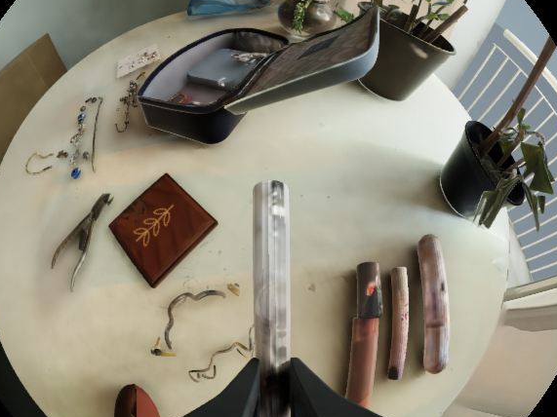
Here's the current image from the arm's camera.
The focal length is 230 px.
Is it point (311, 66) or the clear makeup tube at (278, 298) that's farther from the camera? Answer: Point (311, 66).
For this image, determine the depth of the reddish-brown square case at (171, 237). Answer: About 16.6 cm.
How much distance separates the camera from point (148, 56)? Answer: About 28.2 cm.
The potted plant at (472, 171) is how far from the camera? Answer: About 15.9 cm.
